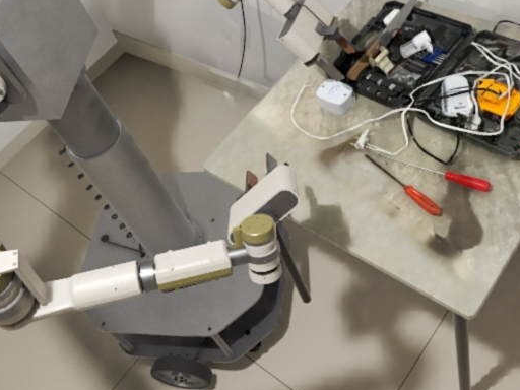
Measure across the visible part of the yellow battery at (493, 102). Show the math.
Physical size ≈ 10.0 cm
Edge pixels: (493, 79), (493, 121)
Size in the image = 121 - 79 = 42 px
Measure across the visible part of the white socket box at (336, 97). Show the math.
Physical size ≈ 9.6 cm
Edge pixels: (318, 90), (353, 104)
Size in the image = √((353 - 318)² + (104 - 90)²) = 38 px
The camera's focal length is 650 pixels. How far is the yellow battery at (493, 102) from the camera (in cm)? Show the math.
Distance from the camera = focal length · physical size / size in the image = 650 · 10.0 / 42 = 154.8 cm
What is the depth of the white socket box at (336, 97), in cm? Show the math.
Distance from the camera = focal length · physical size / size in the image = 650 · 9.6 / 38 = 164.2 cm
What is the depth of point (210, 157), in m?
1.647
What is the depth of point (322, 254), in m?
2.350
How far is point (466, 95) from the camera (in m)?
1.505
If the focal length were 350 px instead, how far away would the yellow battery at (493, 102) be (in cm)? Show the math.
Distance from the camera = focal length · physical size / size in the image = 350 · 10.0 / 42 = 83.3 cm
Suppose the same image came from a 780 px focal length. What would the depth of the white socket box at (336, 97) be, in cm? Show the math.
Distance from the camera = focal length · physical size / size in the image = 780 · 9.6 / 38 = 197.1 cm
